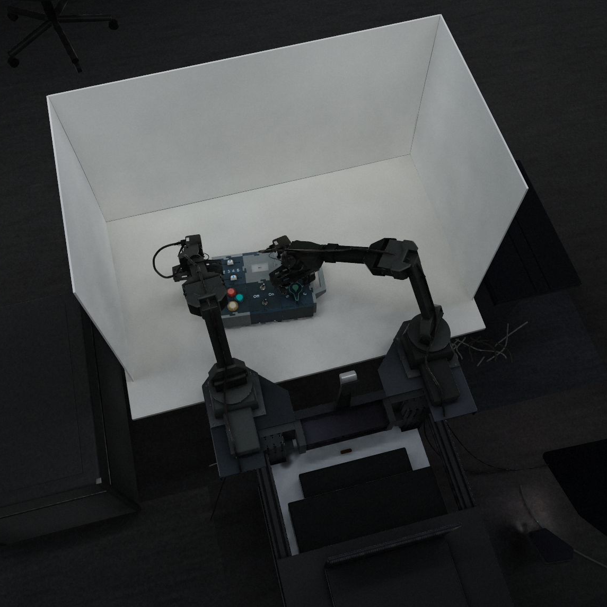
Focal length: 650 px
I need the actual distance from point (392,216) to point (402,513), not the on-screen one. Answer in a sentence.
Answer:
The distance from point (392,216) to point (402,513) is 3.3 ft.
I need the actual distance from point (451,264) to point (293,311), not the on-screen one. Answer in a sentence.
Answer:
The distance from point (451,264) to point (293,311) is 1.9 ft.
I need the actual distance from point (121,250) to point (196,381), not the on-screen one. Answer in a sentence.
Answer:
The distance from point (121,250) to point (196,381) is 1.8 ft.
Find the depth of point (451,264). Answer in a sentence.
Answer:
The picture puts point (451,264) at a depth of 7.2 ft.
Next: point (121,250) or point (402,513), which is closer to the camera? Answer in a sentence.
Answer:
Comparing point (121,250) and point (402,513), the smaller distance from the camera belongs to point (402,513).
